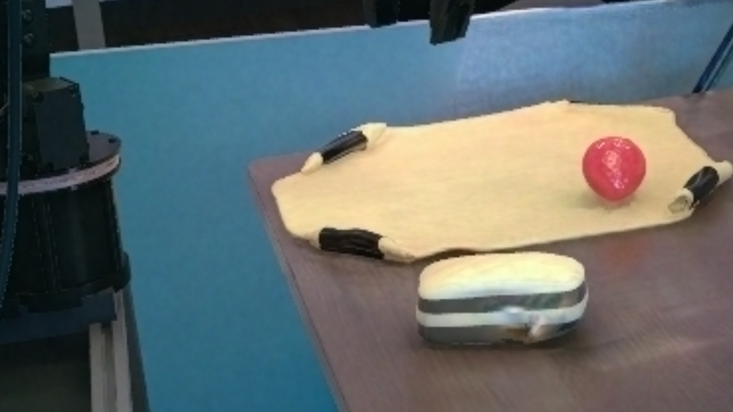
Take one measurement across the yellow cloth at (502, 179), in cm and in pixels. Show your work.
Actual size ≈ 29.7 cm
Endpoints: (277, 207), (707, 155)
Size in the image = √((707 - 277)² + (207 - 155)²) = 433 px
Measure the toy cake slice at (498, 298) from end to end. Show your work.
Actual size ≈ 9.1 cm
Endpoints: (418, 298), (587, 298)
Size in the image = 587 - 418 = 169 px
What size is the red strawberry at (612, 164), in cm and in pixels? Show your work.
Actual size ≈ 4.1 cm
Endpoints: (592, 144), (637, 190)
Size in the image = √((637 - 592)² + (190 - 144)²) = 64 px
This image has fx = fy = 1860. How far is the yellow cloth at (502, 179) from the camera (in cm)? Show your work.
Distance = focal length · actual size / size in the image = 1860 · 29.7 / 433 = 127.6 cm
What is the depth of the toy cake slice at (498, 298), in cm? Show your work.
Distance = focal length · actual size / size in the image = 1860 · 9.1 / 169 = 100.2 cm
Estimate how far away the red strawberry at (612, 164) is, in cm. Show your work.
Distance = focal length · actual size / size in the image = 1860 · 4.1 / 64 = 119.2 cm
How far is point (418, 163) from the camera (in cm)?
133.2
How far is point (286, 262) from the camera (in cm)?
116.4
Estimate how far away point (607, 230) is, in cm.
115.2
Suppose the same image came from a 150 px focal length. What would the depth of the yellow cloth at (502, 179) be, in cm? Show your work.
Distance = focal length · actual size / size in the image = 150 · 29.7 / 433 = 10.3 cm
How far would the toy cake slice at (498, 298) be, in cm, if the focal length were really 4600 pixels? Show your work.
Distance = focal length · actual size / size in the image = 4600 · 9.1 / 169 = 247.7 cm
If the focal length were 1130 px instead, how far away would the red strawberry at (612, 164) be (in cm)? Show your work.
Distance = focal length · actual size / size in the image = 1130 · 4.1 / 64 = 72.4 cm
